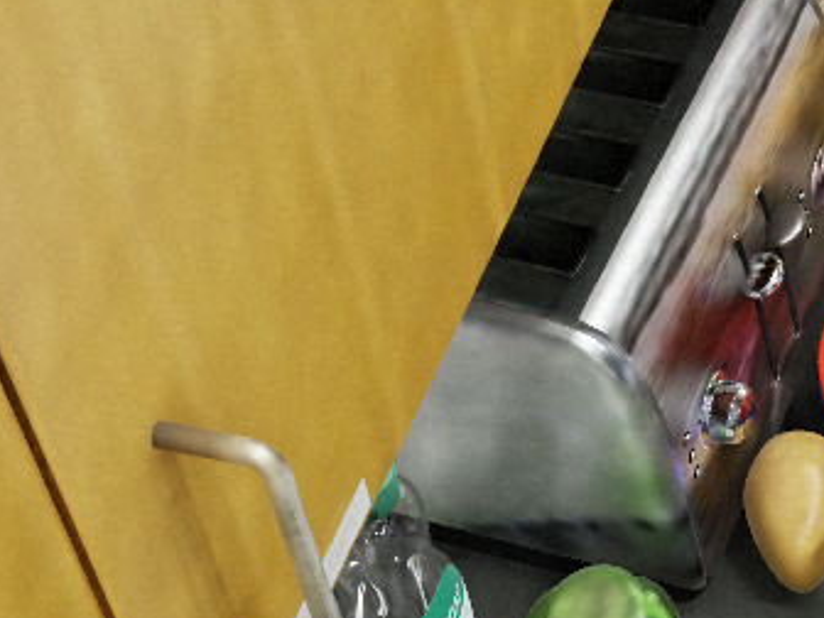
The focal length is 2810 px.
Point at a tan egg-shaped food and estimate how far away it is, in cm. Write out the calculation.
Position in the image: (805, 506)
Endpoints: (797, 432), (797, 590)
Apparent span = 590 - 432 = 158 px
Real span ≈ 8.2 cm
Depth = focal length × real span / apparent span = 2810 × 8.2 / 158 = 145.8 cm
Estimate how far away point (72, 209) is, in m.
0.699
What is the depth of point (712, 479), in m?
1.422
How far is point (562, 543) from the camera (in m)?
1.448
